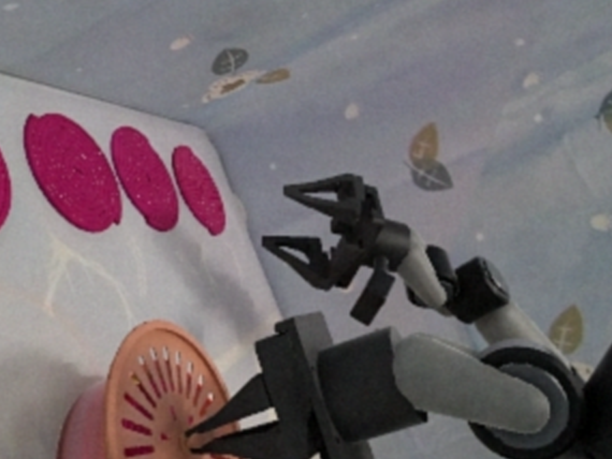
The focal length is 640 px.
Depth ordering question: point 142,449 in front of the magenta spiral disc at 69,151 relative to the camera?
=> Yes
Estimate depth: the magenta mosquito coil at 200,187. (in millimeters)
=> 837
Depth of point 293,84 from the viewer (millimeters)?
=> 912
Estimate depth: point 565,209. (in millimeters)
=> 855
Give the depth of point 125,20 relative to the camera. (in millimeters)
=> 522
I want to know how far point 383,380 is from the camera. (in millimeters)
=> 347
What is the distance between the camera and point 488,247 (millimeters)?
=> 880
